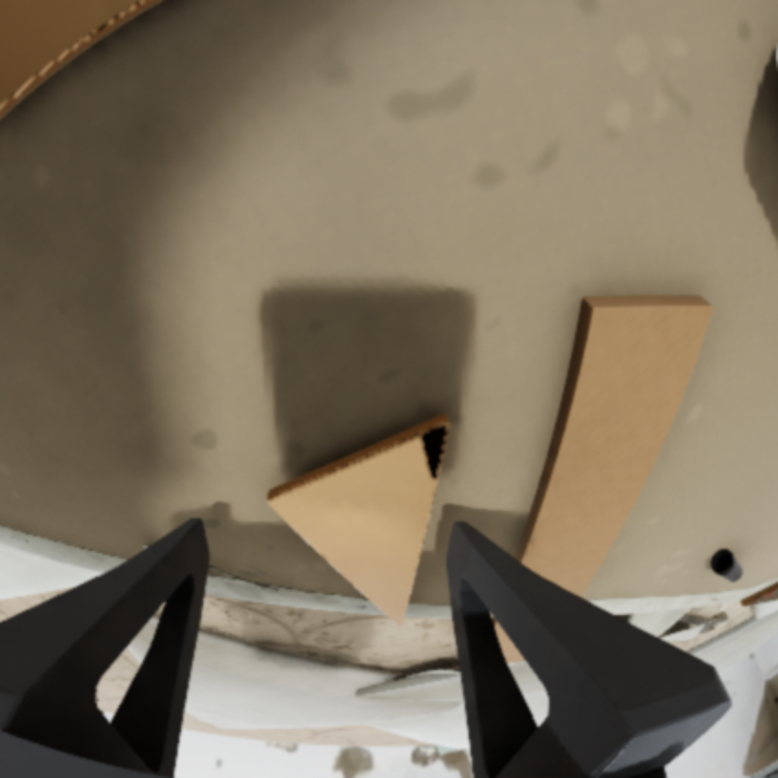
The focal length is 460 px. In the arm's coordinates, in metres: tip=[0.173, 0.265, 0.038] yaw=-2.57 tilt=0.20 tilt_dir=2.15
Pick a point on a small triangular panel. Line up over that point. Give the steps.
Small triangular panel: at (376, 489)
Going straight down, the gripper lands at: (328, 503)
Gap right in the image ≈ 0.013 m
Gap up in the image ≈ 0.006 m
Image right, in the arm's axes = (cos(yaw), sin(yaw)) = (cos(-2.57), sin(-2.57)) = (-0.841, -0.541)
Image up, in the arm's axes = (-sin(yaw), cos(yaw)) = (0.541, -0.841)
Move = gap right × image right + gap up × image up = 0.013 × (-0.841, -0.541) + 0.006 × (0.541, -0.841) = (-0.008, -0.012) m
Target = tip + move = (0.173, 0.265) + (-0.008, -0.012) = (0.165, 0.253) m
Distance to move = √((-0.008)² + (-0.012)²) = 0.014 m
Lined up before the move (within 0.02 m)? 0.014 < 0.02, so yes
